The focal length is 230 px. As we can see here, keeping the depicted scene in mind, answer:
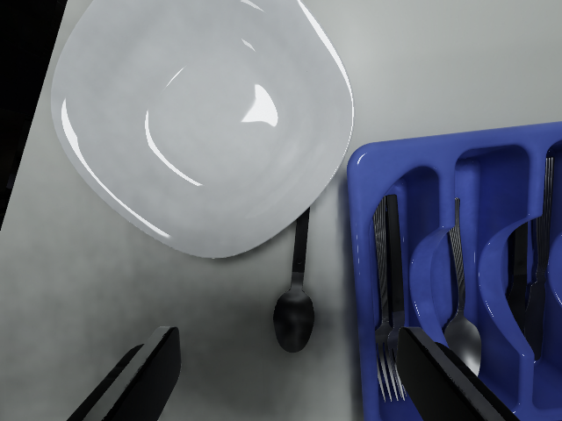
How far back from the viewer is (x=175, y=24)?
0.183 meters

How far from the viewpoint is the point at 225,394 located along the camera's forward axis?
0.249 m

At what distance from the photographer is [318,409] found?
252 mm

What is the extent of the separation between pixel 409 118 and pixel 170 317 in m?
0.302

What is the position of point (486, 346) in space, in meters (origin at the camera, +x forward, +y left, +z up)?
(0.227, -0.203, -0.134)

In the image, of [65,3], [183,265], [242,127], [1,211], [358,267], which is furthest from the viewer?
[65,3]

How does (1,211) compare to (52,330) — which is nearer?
(52,330)

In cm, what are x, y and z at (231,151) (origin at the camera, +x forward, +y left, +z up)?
(20.9, 4.5, 5.4)

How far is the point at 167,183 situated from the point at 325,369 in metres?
0.248

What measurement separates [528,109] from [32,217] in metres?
0.473

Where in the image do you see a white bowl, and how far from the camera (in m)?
(169, 155), 0.209 m

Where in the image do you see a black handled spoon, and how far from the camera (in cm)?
(291, 321), 23.2 cm

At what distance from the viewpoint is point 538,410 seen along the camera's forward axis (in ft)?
0.668

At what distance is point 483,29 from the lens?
0.199 metres

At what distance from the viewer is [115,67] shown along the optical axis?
0.598 feet

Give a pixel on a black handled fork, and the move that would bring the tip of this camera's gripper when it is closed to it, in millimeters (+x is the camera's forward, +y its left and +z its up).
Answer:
[396, 289], offset (118, -108, -25)

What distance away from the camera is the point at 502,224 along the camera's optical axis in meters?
0.198

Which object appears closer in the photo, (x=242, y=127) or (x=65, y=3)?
(x=242, y=127)

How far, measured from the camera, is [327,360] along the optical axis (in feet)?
0.800

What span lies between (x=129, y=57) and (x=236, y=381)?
0.322 meters
